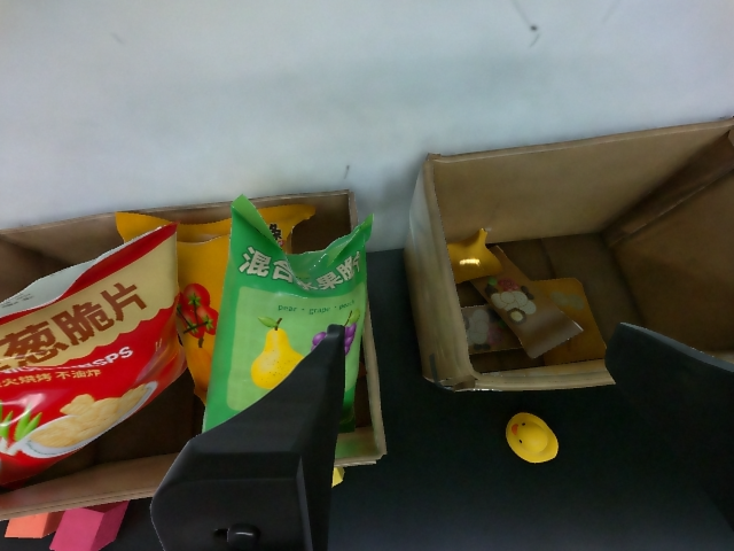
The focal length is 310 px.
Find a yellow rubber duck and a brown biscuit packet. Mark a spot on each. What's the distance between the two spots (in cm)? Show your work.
Yellow rubber duck: at (520, 433), depth ~ 31.2 cm
Brown biscuit packet: at (525, 304), depth ~ 34.3 cm
Gap in the image plane ~ 12.7 cm
Depth gap = 34.3 - 31.2 = 3.1 cm
Total distance = sqrt(gap in the image plane**2 + depth gap**2) = sqrt(12.7**2 + 3.1**2) = 13.1 cm
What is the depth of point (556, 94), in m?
0.213
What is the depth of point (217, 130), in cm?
20.4
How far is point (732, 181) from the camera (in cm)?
26.0
